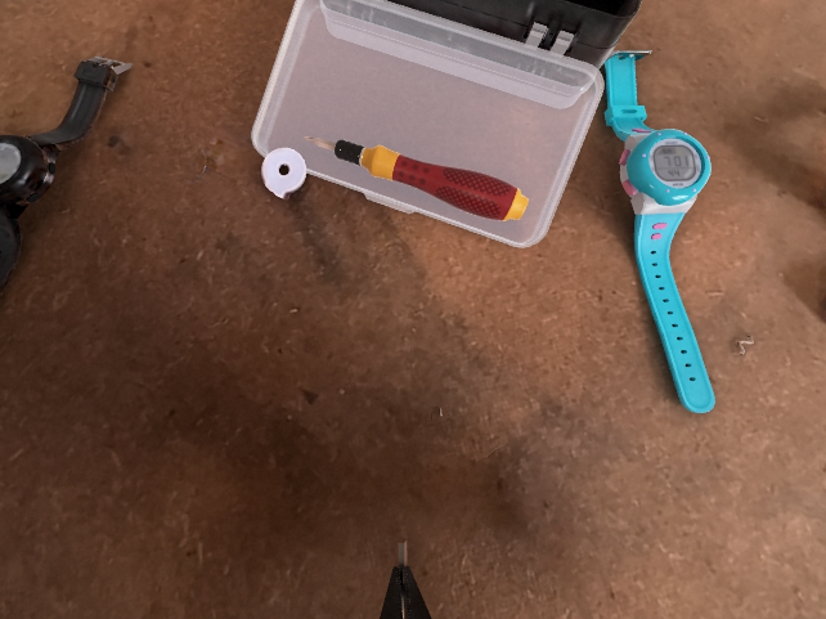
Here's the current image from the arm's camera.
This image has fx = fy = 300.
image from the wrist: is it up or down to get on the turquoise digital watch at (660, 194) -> up
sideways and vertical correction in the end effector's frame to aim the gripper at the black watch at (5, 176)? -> left: 0.196 m, then up: 0.165 m
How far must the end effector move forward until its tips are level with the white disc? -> 0.050 m
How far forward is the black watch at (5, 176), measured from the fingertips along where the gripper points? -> 0.037 m
